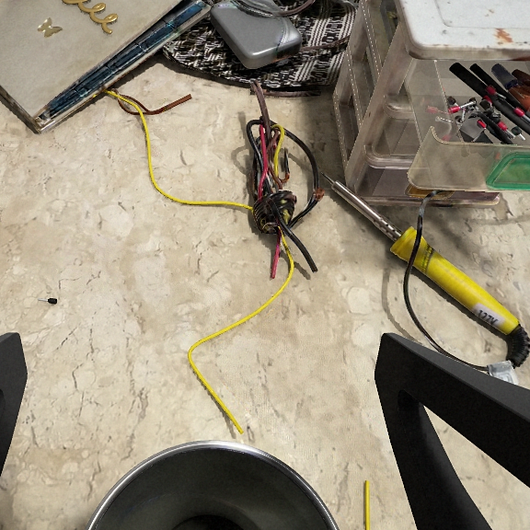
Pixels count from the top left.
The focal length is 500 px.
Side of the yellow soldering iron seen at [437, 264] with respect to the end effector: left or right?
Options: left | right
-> right
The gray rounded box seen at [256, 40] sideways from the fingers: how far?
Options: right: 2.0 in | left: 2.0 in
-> right: 2.0 in
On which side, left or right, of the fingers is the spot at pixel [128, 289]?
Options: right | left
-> left
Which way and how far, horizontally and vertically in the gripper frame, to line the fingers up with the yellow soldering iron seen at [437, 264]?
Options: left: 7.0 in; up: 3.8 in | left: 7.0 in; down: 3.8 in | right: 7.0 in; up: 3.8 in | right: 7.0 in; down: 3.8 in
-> right: 7.0 in; down: 3.8 in
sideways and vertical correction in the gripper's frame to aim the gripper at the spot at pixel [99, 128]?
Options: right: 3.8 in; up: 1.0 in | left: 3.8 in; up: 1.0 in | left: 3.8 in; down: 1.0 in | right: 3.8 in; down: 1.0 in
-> left: 3.8 in; down: 1.0 in
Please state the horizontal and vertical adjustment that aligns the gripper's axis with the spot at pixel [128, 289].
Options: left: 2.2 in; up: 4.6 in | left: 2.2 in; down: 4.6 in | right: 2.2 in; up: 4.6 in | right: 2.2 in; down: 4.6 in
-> left: 2.2 in; down: 4.6 in
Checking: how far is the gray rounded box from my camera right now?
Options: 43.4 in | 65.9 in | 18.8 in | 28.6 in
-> 18.8 in
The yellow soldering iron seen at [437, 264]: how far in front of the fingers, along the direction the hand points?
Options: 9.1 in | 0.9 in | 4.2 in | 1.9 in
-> 9.1 in
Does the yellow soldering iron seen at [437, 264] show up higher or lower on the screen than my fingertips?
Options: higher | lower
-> higher
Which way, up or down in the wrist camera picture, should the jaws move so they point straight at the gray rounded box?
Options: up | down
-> up
